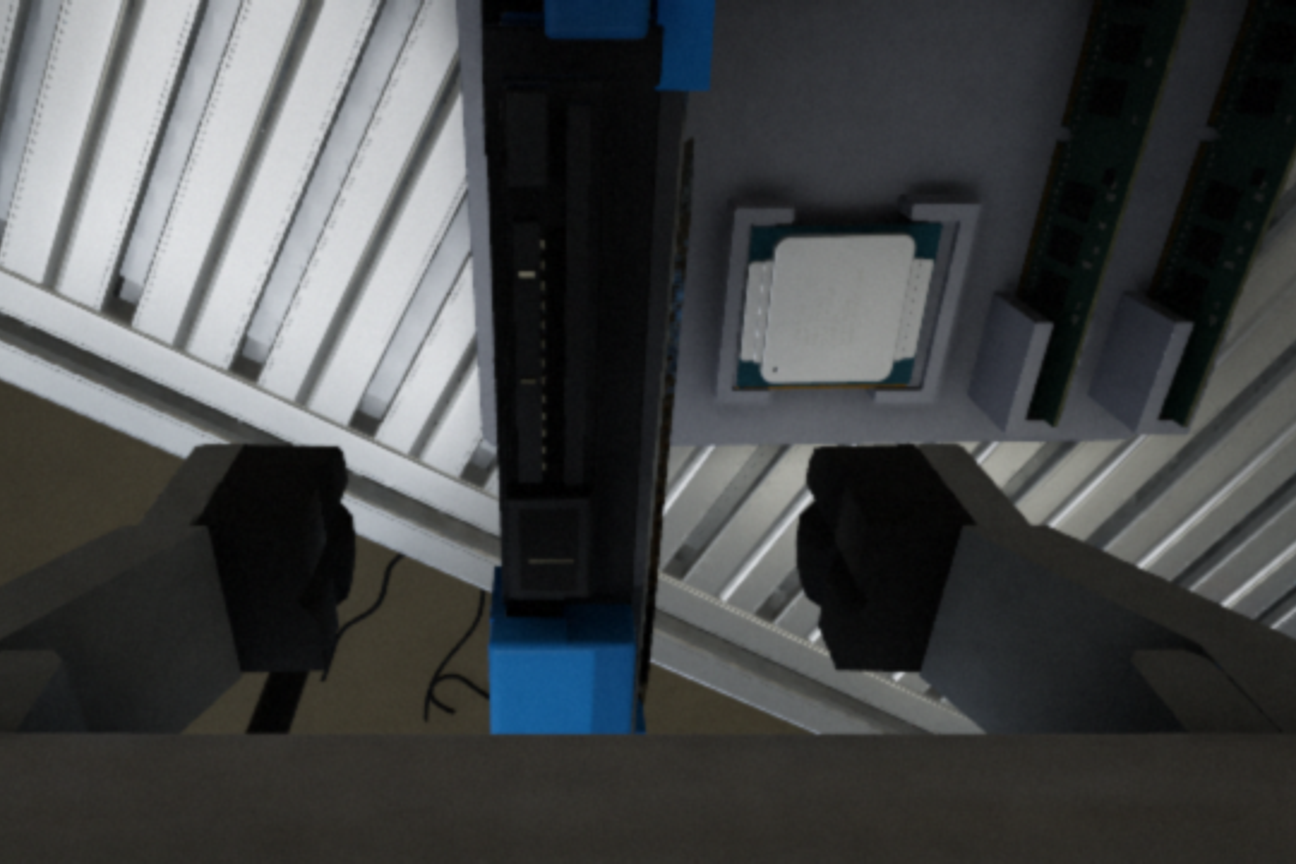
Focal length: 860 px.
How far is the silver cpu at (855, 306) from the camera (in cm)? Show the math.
Actual span ≈ 5.1 cm
Edge pixels: (744, 306), (926, 306)
Span in the image = 926 - 744 = 182 px
Distance = focal length * actual span / span in the image = 860 * 5.1 / 182 = 24.1 cm
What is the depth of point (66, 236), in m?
0.25
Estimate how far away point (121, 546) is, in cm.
7.2
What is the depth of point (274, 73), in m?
0.23
